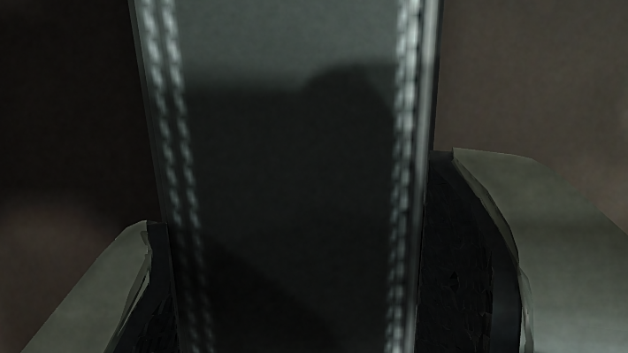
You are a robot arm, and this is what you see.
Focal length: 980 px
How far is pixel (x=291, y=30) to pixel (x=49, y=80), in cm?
about 5.6 centimeters
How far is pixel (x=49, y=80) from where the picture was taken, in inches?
about 5.9 inches
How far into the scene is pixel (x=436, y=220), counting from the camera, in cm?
about 10.2 centimeters
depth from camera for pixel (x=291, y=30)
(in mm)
about 109 millimeters
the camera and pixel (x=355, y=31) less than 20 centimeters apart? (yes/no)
yes
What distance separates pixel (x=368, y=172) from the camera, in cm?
about 12.1 centimeters
